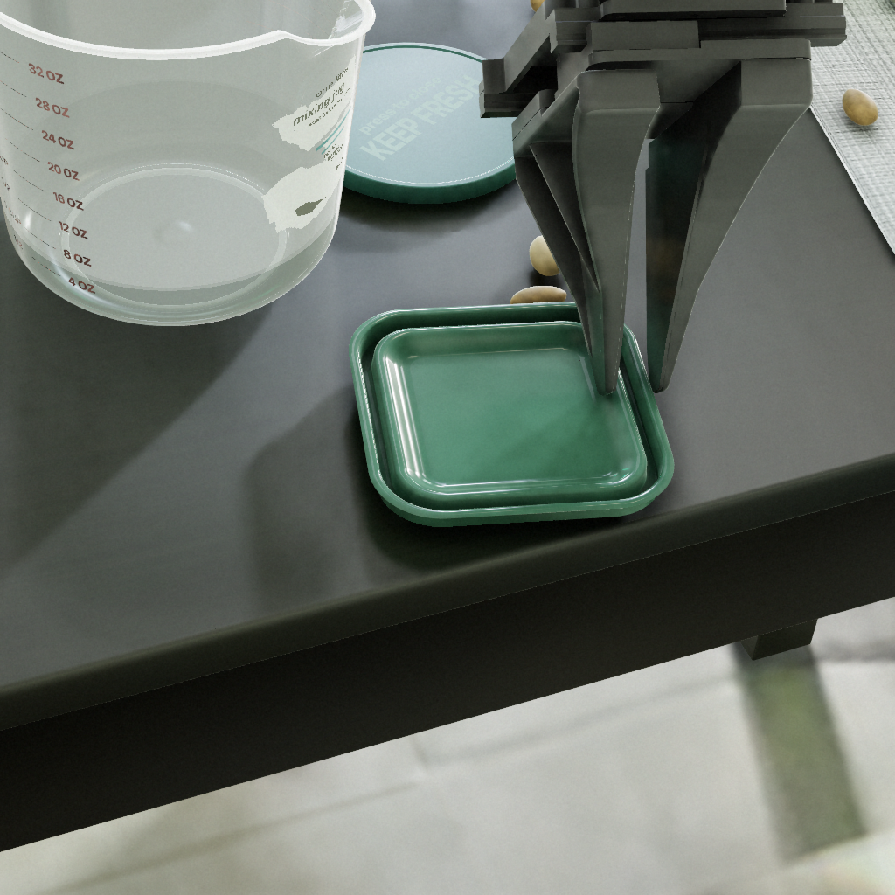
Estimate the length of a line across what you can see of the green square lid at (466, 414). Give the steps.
Actual size ≈ 9.1 cm
Endpoints: (360, 421), (656, 404)
Apparent size = sqrt((656 - 360)^2 + (421 - 404)^2) = 296 px
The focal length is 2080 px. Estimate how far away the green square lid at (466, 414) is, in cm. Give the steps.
Depth = focal length * actual size / apparent size = 2080 * 9.1 / 296 = 63.9 cm
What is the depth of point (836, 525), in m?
0.682
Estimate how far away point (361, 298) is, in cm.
67.7
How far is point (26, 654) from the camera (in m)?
0.563
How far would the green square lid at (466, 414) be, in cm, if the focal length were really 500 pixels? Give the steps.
Depth = focal length * actual size / apparent size = 500 * 9.1 / 296 = 15.4 cm
